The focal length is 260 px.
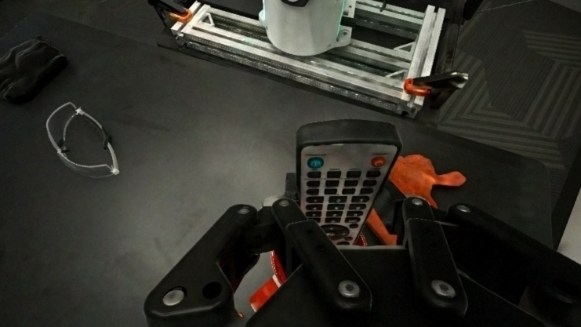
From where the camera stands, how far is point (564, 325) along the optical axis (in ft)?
0.238

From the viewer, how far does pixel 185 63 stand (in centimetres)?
48.2

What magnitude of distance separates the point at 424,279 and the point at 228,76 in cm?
46.6

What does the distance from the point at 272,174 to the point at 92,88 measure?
36.1cm

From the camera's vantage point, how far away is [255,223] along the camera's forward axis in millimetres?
116

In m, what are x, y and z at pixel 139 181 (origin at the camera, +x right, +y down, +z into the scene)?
(-0.223, 0.027, 0.387)

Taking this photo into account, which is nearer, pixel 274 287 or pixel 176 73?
pixel 274 287

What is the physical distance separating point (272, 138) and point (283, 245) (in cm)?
30.5

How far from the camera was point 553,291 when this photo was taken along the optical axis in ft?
0.239

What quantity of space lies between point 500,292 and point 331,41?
17.81 inches

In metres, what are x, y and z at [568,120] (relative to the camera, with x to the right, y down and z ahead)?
(1.557, -0.241, 1.416)

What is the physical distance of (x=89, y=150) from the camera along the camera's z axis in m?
0.409

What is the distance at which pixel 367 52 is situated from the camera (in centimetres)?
48.8

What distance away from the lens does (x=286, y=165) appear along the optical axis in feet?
1.300

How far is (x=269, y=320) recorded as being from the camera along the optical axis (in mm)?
68

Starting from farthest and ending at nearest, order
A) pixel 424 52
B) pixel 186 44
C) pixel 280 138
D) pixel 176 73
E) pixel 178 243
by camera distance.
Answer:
pixel 186 44 > pixel 424 52 > pixel 176 73 > pixel 280 138 > pixel 178 243

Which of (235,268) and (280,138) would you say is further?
(280,138)
